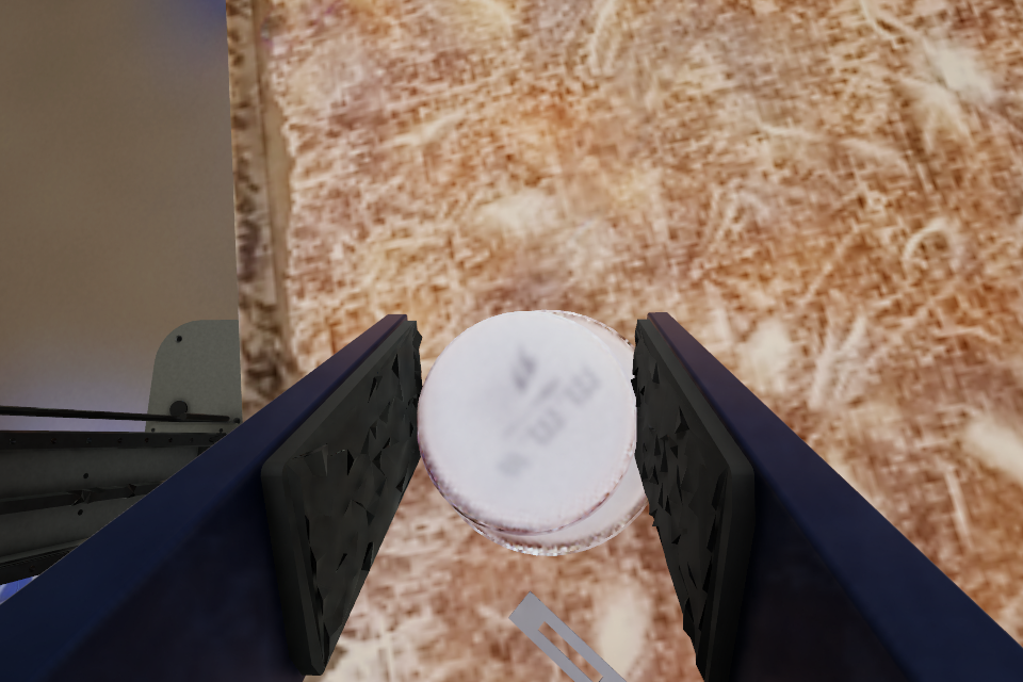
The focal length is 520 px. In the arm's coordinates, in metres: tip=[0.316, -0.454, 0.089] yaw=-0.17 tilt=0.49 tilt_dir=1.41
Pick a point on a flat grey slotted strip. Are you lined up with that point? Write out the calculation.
Flat grey slotted strip: at (528, 623)
Spot straight below the gripper: (536, 402)
Offset right in the picture ~ -0.003 m
Offset up in the picture ~ -0.061 m
Picture right, in the arm's axes = (cos(yaw), sin(yaw)) = (cos(-0.17), sin(-0.17)) = (0.986, -0.169)
Picture up, in the arm's axes = (-sin(yaw), cos(yaw)) = (0.169, 0.986)
Move = offset right * picture right + offset up * picture up = -0.003 * (0.986, -0.169) + (-0.061) * (0.169, 0.986) = (-0.013, -0.060) m
New position = tip + move = (0.316, -0.454) + (-0.013, -0.060) = (0.303, -0.514) m
Distance to move = sqrt((-0.013)**2 + (-0.060)**2) = 0.061 m
Lined up (within 0.02 m)? 0.061 >= 0.02, so no
